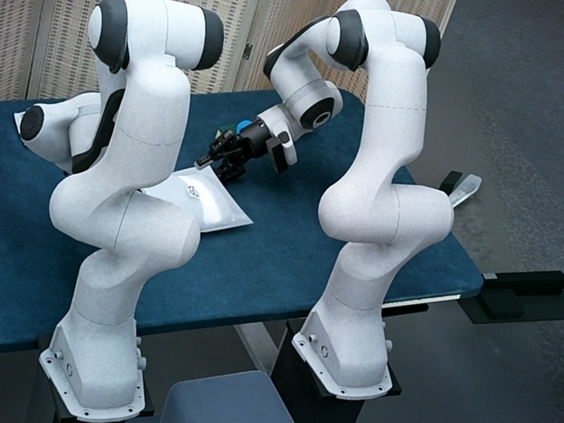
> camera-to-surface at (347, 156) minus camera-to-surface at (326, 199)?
approximately 2.5ft
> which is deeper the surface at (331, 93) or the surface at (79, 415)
the surface at (331, 93)
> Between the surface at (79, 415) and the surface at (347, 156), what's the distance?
approximately 3.6ft
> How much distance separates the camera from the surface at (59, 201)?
approximately 7.5ft
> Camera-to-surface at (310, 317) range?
approximately 8.8ft
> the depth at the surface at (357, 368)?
approximately 8.6ft
